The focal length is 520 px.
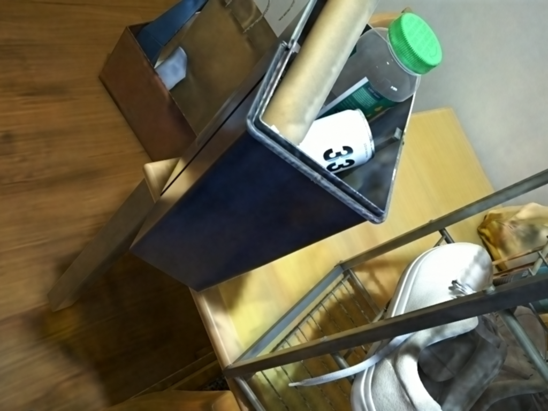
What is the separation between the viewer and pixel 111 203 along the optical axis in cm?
150.8

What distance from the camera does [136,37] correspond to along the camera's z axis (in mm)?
1543

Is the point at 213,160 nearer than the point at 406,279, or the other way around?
the point at 213,160

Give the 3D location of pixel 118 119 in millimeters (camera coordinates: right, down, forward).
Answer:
(-491, -270, 1627)

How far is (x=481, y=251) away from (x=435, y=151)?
1.911 ft

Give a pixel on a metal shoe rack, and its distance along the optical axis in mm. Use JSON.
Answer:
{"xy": [491, 300], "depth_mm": 386}

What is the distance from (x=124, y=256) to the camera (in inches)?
57.92

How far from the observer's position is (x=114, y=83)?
1600 millimetres

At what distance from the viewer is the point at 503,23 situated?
119.2cm

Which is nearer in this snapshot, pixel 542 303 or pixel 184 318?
pixel 542 303

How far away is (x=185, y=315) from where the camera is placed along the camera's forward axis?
1.510 m

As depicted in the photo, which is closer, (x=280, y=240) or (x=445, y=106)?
(x=280, y=240)

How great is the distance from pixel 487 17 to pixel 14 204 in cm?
126.8

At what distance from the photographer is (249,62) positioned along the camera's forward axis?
54.83 inches

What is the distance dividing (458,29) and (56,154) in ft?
3.701

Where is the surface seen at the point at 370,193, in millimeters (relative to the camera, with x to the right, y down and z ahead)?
(91, -11, 488)

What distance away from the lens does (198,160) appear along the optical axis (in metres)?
0.578

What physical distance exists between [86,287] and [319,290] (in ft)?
2.043
